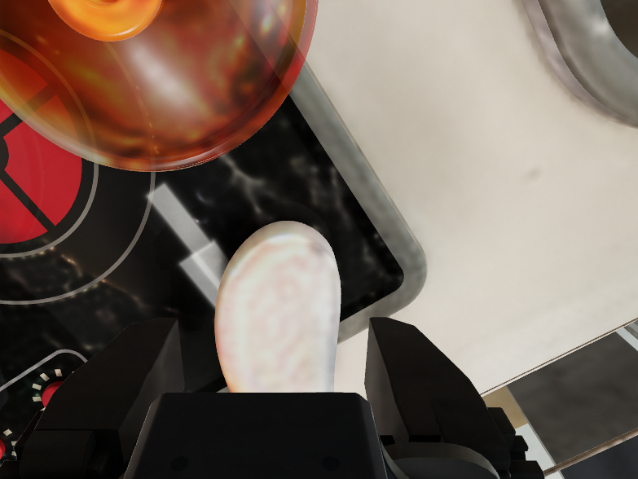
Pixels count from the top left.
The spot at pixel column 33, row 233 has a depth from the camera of 132 mm.
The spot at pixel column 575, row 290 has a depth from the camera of 153 mm.
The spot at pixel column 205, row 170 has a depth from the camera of 129 mm.
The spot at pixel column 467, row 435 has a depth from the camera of 87 mm.
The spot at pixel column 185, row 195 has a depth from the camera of 131 mm.
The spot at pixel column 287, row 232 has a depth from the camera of 122 mm.
